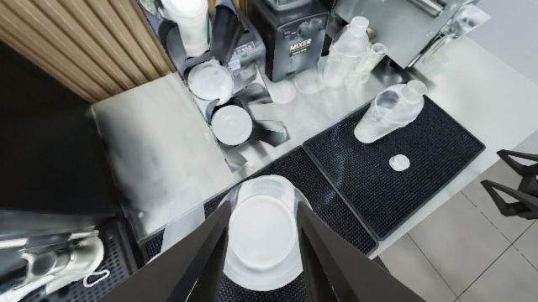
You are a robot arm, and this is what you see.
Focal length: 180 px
Please say whether the clear shaker seen at (383, 116) lies to the right of the robot's hand.
Answer: yes
